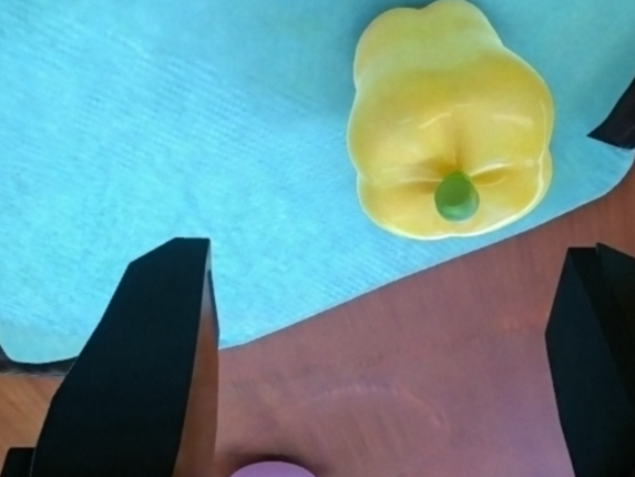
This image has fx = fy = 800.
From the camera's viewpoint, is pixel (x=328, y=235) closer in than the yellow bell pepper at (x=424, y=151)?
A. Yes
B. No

B

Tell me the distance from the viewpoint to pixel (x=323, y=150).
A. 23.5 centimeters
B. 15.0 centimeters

A

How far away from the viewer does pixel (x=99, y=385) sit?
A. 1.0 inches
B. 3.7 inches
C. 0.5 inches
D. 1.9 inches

B

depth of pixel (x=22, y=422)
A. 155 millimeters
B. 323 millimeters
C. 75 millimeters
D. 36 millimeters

B

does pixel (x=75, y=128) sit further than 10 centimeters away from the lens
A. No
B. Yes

B

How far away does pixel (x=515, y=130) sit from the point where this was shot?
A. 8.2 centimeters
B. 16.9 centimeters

B

